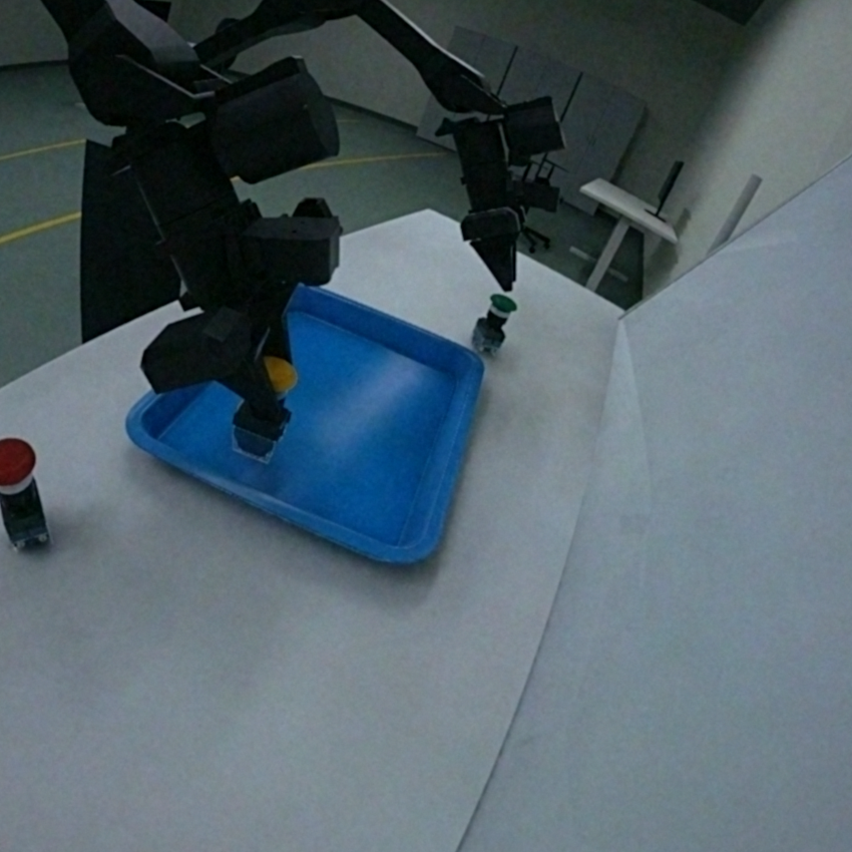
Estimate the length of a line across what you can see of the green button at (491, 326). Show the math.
Real span ≈ 8.2 cm
Endpoints: (482, 350), (505, 295)
Apparent span = √((505 - 482)² + (350 - 295)²) = 60 px
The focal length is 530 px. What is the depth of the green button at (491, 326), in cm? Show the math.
Depth = focal length × real span / apparent span = 530 × 8.2 / 60 = 72.4 cm
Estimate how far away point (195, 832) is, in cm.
21.7
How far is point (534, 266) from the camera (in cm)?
110.9
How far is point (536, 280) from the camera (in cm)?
103.7
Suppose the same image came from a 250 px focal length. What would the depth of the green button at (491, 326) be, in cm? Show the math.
Depth = focal length × real span / apparent span = 250 × 8.2 / 60 = 34.2 cm
